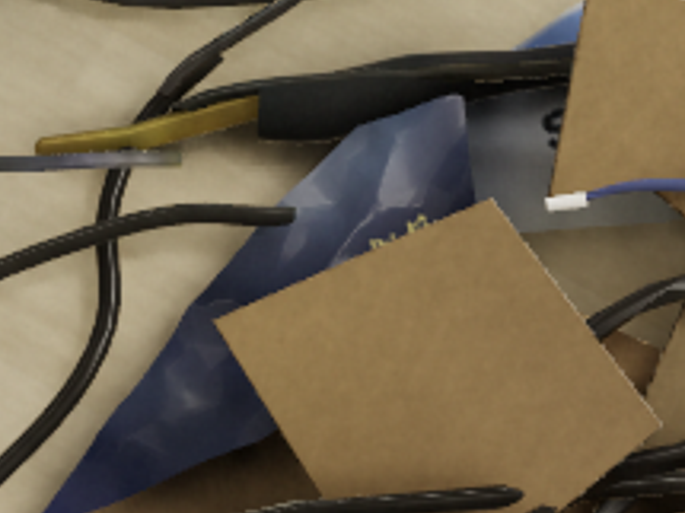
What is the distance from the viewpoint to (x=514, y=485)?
1175 mm

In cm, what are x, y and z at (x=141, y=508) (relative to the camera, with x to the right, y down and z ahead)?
(-5.1, 6.4, 122.9)

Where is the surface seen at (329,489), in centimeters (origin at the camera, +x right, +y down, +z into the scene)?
(-0.3, 5.7, 118.2)

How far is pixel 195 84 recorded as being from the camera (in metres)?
1.27

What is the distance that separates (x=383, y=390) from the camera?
118.1cm

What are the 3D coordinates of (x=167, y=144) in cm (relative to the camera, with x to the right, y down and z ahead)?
(-4.6, -2.9, 127.0)

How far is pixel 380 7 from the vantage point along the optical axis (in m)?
1.28

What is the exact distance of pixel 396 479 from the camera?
1.18 meters

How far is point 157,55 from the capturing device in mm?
1276

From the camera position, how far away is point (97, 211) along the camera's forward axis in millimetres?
1258

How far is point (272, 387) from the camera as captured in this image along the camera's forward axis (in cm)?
118.5

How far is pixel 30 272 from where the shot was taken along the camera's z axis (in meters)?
1.26
